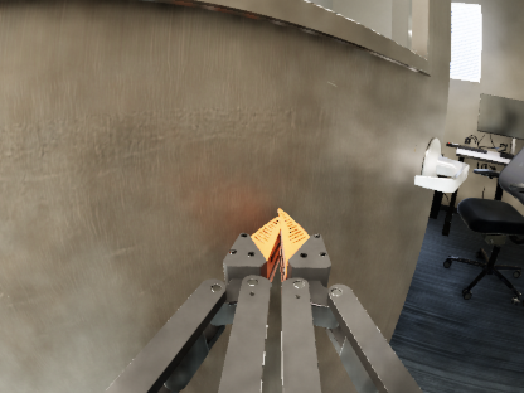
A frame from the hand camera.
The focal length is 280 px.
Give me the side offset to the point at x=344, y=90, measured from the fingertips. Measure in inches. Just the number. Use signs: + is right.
2.2
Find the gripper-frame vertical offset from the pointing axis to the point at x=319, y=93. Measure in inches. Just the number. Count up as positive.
3.5
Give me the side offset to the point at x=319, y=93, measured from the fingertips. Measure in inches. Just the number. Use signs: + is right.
1.2
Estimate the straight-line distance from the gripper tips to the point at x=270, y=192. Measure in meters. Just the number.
0.027
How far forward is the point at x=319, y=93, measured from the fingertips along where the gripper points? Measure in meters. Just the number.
0.045
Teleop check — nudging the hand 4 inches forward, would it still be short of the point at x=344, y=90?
No.
